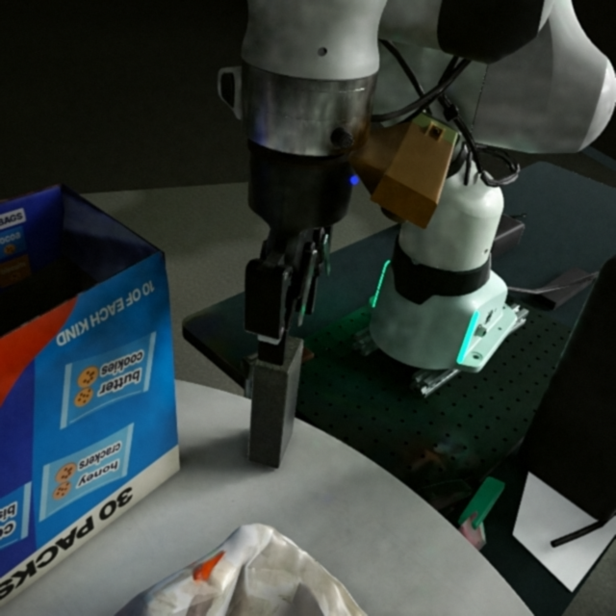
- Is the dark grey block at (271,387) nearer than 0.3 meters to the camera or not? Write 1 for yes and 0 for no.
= 0
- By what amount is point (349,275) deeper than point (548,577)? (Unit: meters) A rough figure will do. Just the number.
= 0.42
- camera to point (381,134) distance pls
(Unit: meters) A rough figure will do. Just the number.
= 0.42
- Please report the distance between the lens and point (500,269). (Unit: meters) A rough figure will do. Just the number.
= 1.10
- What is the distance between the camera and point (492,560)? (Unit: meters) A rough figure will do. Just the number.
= 0.63
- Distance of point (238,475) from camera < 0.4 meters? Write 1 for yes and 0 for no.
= 0
